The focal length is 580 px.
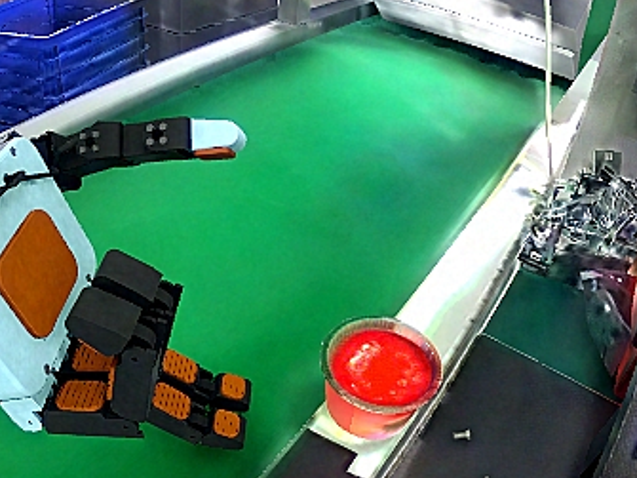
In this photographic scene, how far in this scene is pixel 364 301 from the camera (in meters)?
0.485

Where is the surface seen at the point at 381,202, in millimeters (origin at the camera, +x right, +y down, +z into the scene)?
(66, -38, 607)

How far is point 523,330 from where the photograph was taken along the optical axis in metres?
0.485

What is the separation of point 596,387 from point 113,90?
2.053ft

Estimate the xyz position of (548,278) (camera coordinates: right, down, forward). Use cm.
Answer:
(22.8, 3.6, 54.6)

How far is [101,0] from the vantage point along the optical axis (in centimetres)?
173.8

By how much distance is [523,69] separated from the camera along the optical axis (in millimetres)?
1024

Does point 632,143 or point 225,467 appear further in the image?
point 632,143

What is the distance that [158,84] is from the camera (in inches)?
28.21

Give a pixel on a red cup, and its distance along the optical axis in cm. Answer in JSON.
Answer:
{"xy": [354, 368], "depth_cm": 33.7}

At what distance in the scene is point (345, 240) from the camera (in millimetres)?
549

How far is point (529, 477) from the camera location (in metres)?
0.354

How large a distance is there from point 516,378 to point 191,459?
0.820 feet

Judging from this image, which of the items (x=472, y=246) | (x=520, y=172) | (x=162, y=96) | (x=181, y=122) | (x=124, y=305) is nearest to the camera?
(x=124, y=305)

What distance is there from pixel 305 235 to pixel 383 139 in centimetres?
22.5

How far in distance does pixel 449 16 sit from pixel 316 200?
0.597m

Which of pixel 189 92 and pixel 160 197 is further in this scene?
pixel 189 92

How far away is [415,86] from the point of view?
86.4 centimetres
